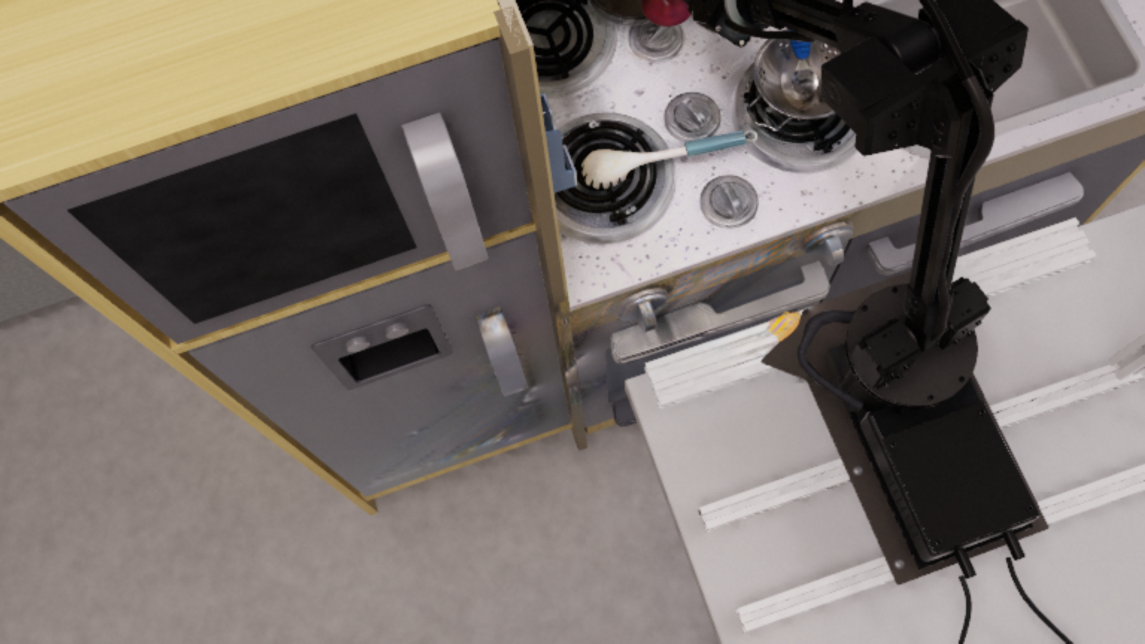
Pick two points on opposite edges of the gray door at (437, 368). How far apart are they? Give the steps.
Physical size ≈ 28.6 cm
Edge pixels: (276, 424), (553, 328)
Size in pixels = √((553 − 276)² + (424 − 328)²) = 293 px
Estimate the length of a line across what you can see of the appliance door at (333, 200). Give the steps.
Physical size ≈ 28.6 cm
Edge pixels: (97, 279), (517, 140)
Size in pixels = √((517 − 97)² + (279 − 140)²) = 442 px
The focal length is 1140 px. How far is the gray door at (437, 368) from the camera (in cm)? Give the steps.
Depth = focal length × physical size / size in pixels = 1140 × 28.6 / 293 = 111.3 cm
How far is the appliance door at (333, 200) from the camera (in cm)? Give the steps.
Depth = focal length × physical size / size in pixels = 1140 × 28.6 / 442 = 73.8 cm
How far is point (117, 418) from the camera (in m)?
1.672
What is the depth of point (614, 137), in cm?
108.7
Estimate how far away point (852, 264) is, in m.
1.254
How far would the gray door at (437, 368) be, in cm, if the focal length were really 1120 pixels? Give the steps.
Depth = focal length × physical size / size in pixels = 1120 × 28.6 / 293 = 109.3 cm
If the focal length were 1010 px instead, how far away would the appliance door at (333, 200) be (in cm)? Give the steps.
Depth = focal length × physical size / size in pixels = 1010 × 28.6 / 442 = 65.4 cm
